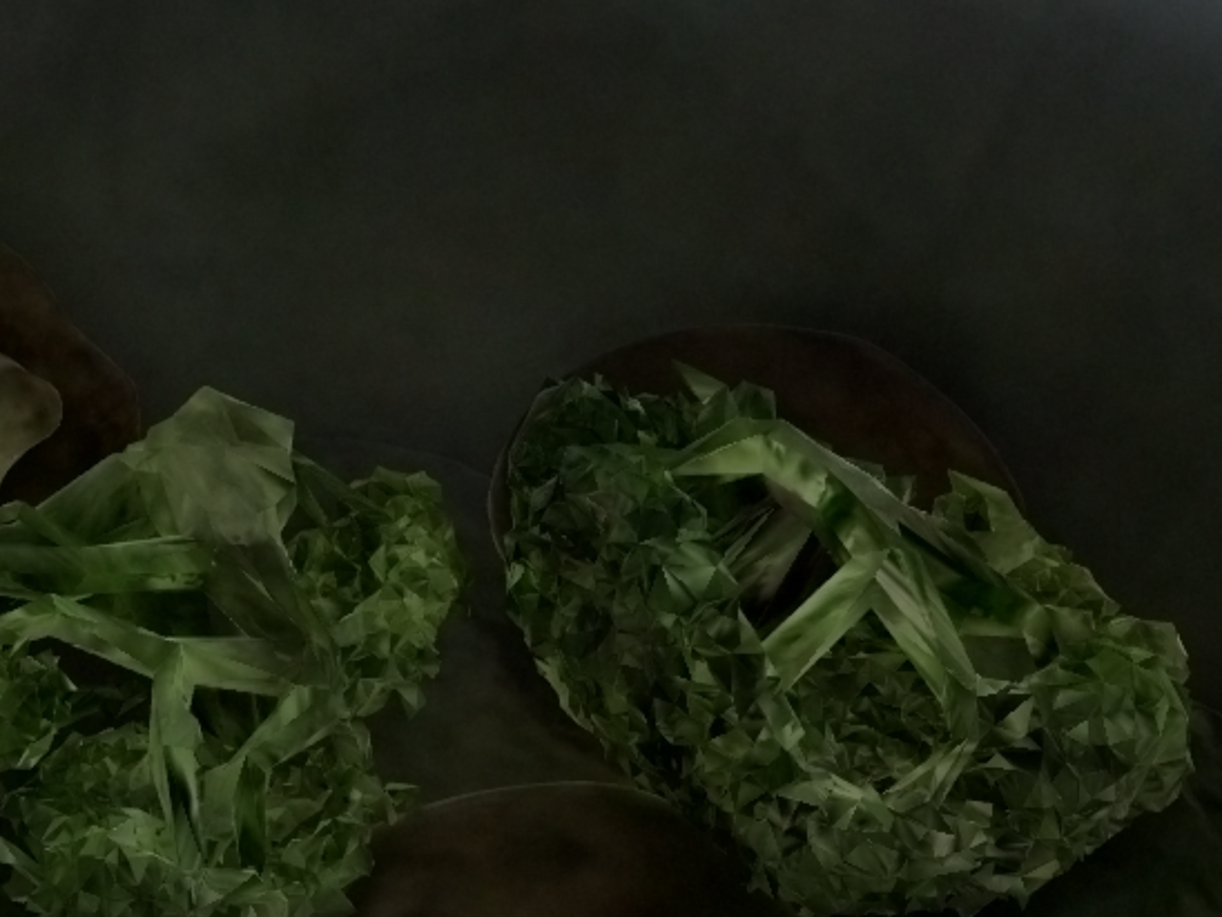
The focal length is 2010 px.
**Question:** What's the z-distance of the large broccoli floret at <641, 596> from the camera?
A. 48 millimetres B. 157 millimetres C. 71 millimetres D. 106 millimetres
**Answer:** B. 157 millimetres

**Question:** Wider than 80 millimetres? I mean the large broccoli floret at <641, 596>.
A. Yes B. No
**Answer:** B. No

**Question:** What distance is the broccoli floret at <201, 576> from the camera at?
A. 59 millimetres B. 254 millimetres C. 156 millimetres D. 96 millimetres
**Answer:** C. 156 millimetres

